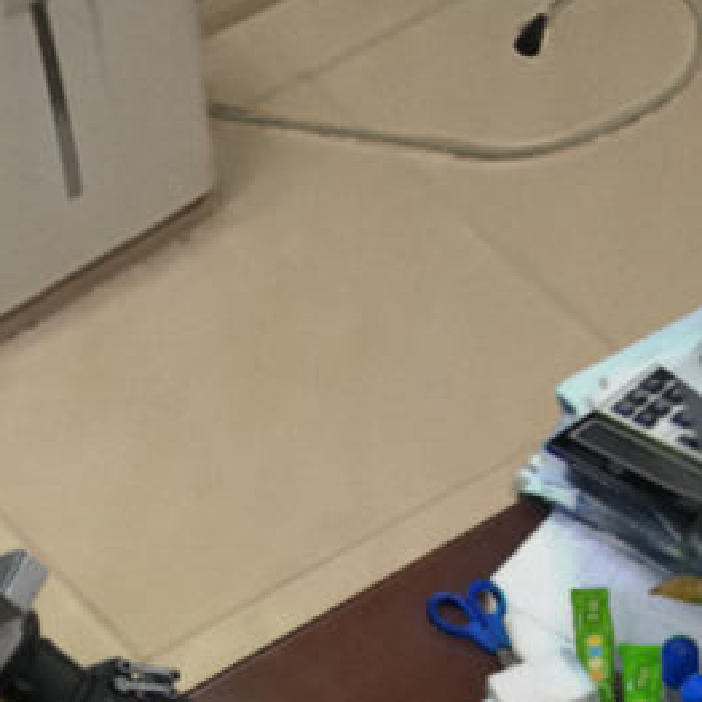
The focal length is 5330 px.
1. Tell me the distance from the viewpoint to the desk calculator near 660,427. A rough figure will do.
4.0m
2. What's the 3D distance the blue scissors near 491,639 to the desk calculator near 660,427? A rough figure will do.
0.2m
3. Let me know the depth of the surface at 60,454. A rough figure will do.
5.2m
4. How far is the surface at 60,454 located from the surface at 440,229? A rough figure will do.
0.5m
5. Is the blue scissors near 491,639 more remote from the camera than the surface at 574,188? Answer yes or no.
No
6. For this image, determine the depth of the surface at 196,381. A rough figure will do.
5.3m
7. The surface at 574,188 and the surface at 170,454: distance? A rough figure will do.
0.5m
8. How far is the surface at 427,529 located from the surface at 196,381? A rough figure will do.
0.3m
